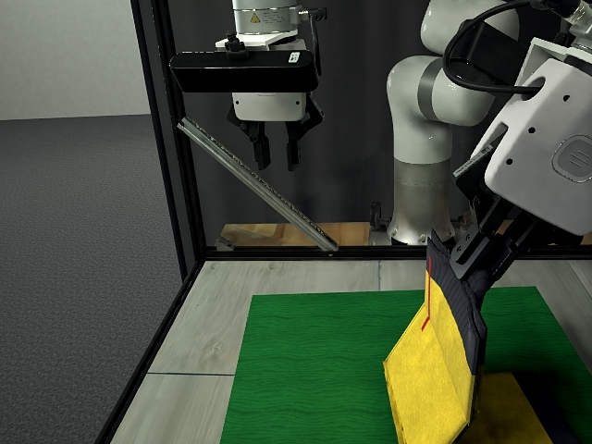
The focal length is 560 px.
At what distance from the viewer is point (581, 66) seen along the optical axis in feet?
1.21

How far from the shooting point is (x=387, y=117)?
1.36 m

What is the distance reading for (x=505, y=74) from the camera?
17.76 inches

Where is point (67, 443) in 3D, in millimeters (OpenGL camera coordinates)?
(-694, -671, -1688)

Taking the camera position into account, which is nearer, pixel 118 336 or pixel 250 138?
pixel 250 138

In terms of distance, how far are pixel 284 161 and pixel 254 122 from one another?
748 millimetres

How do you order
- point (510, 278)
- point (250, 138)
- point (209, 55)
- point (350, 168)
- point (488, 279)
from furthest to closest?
point (350, 168), point (510, 278), point (250, 138), point (209, 55), point (488, 279)

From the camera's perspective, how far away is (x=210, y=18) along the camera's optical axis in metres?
1.38

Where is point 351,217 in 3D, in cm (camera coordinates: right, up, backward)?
(15.0, 1.1, -151.8)

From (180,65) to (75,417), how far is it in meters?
1.51

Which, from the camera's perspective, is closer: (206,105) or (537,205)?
(537,205)

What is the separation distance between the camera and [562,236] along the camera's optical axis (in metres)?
0.43

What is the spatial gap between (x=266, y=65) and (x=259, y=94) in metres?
0.11

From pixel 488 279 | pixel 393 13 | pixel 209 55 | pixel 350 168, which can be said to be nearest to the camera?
pixel 488 279

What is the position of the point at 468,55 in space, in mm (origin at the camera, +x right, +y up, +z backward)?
(138, 133, -444)

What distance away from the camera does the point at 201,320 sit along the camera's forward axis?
32.79 inches

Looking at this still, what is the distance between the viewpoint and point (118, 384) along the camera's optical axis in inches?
75.31

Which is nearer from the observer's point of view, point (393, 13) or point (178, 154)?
point (178, 154)

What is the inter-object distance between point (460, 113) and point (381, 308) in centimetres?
32.2

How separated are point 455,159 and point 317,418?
958 mm

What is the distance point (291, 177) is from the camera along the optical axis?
1.50 meters

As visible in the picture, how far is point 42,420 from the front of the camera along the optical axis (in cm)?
178.4

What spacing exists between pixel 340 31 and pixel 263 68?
77.5 cm
